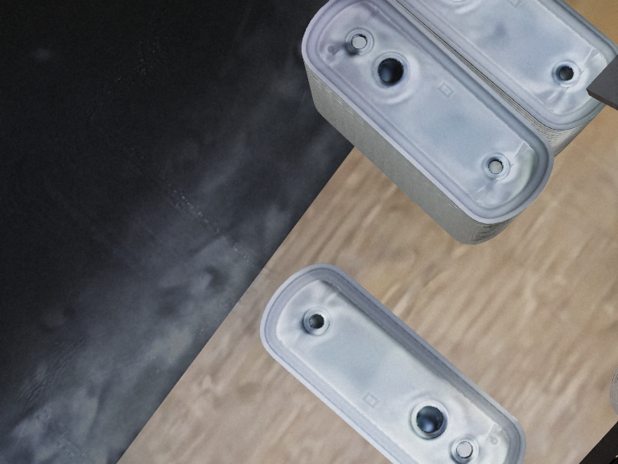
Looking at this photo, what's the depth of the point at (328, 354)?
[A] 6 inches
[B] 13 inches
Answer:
B
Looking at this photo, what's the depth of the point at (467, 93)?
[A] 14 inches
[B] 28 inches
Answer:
A
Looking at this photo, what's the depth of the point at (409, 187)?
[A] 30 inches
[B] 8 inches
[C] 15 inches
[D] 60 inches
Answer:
C
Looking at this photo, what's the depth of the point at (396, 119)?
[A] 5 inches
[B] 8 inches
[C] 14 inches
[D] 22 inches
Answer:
C
